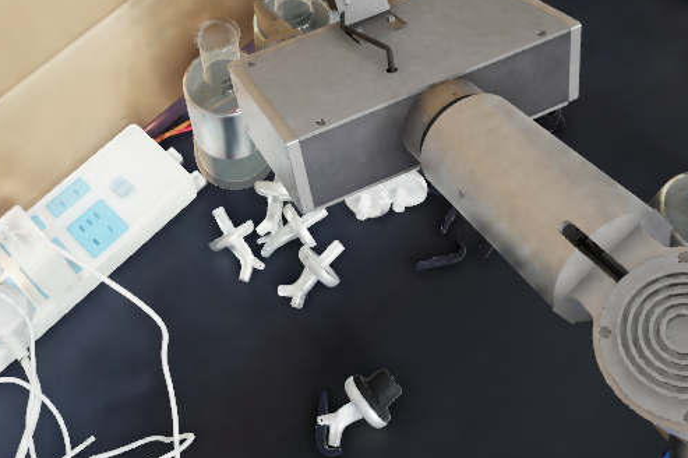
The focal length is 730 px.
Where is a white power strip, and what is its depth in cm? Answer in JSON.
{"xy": [124, 196], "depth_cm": 52.8}
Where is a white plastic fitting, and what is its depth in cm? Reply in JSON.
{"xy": [286, 232], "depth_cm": 51.9}
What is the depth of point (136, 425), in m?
0.478
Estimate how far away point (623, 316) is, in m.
0.232
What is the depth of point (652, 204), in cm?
44.0
